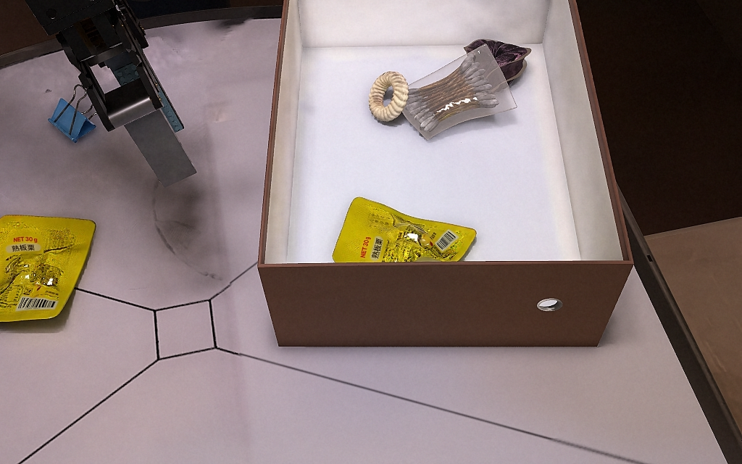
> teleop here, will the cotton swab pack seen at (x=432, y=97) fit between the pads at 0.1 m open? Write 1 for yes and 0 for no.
1
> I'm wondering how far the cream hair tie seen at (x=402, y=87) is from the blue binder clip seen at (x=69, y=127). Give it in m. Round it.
They're about 0.31 m apart.
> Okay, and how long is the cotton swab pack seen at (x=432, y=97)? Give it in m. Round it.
0.10 m or so.
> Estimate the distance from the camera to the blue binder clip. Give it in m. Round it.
About 0.76 m from the camera.
